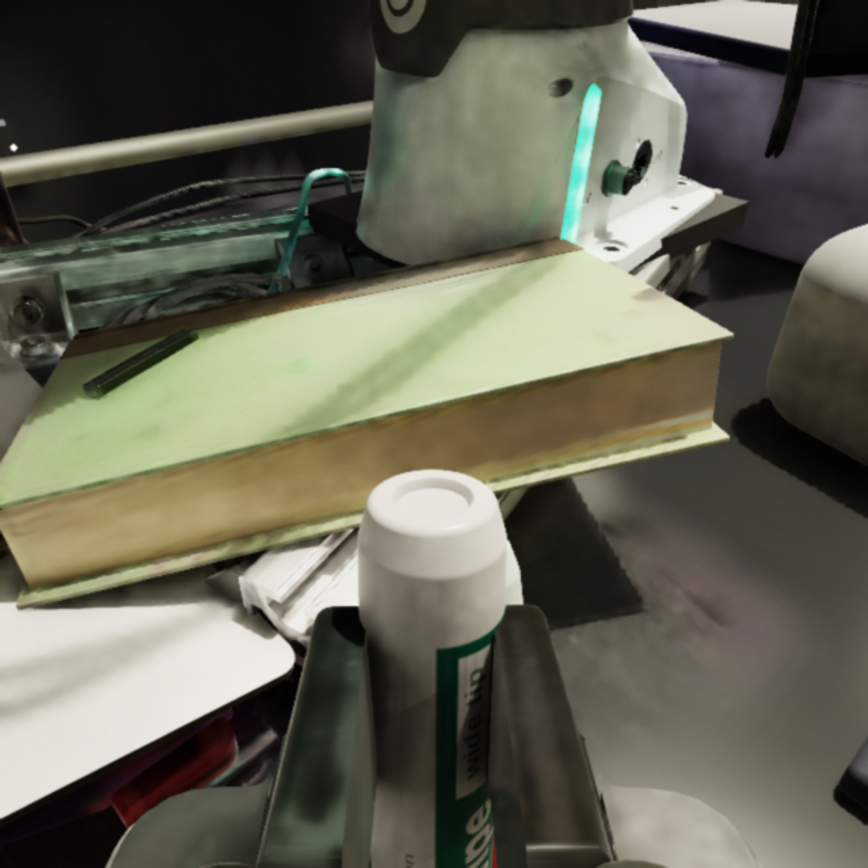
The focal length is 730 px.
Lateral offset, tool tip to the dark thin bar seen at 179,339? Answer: left by 3.7 inches
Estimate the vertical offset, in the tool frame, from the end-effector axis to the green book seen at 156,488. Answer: down by 0.8 inches
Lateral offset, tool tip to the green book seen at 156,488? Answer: left by 3.0 inches
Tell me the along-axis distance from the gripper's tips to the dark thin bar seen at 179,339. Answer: 7.4 inches
